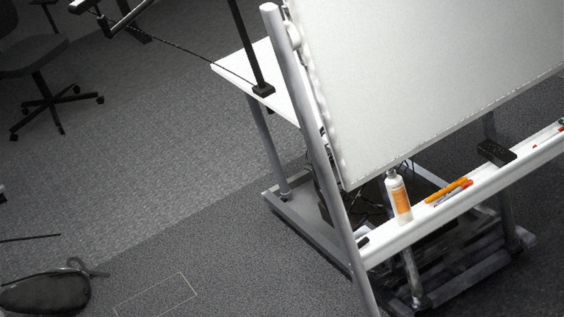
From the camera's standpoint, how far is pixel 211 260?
398.2cm

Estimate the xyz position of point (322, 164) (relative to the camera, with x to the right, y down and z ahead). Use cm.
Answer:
(9.6, 1.5, 218.8)

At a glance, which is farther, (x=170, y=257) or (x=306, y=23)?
(x=170, y=257)

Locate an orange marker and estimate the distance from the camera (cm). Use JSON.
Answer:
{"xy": [446, 191], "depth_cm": 251.4}

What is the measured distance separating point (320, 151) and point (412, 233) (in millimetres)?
412

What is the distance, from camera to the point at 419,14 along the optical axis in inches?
86.47

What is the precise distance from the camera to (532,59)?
2413mm

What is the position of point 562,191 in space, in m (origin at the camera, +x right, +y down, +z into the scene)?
(1.124, 0.131, 3.652)

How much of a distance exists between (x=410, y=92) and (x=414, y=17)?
0.190 metres

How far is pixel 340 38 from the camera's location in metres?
2.118

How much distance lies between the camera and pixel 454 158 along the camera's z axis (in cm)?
408.4

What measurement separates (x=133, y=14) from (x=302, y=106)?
35.53 inches

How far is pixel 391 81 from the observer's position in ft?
7.305

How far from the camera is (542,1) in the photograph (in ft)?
7.741

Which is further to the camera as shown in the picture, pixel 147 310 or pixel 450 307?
pixel 147 310

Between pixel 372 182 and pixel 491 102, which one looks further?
pixel 372 182

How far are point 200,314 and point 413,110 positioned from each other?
1.711 meters

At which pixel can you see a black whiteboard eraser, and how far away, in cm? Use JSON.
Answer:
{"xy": [492, 147], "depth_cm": 257.5}

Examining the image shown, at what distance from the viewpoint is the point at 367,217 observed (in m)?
3.093
